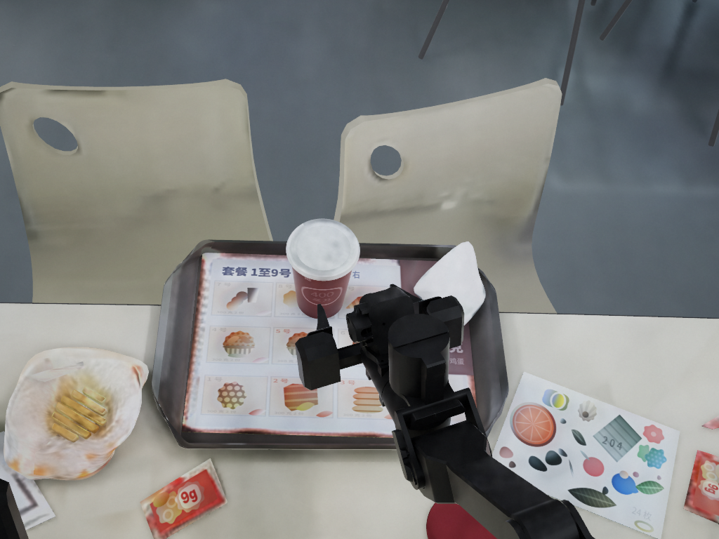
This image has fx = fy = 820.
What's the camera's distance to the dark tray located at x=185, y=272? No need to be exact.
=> 43 inches.
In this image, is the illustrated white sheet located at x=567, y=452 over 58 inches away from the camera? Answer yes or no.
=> No.
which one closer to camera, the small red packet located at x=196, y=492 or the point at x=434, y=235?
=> The small red packet located at x=196, y=492.
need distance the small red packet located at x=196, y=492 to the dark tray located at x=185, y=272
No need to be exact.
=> 12 inches.
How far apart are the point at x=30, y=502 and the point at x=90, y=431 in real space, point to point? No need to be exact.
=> 4 inches.
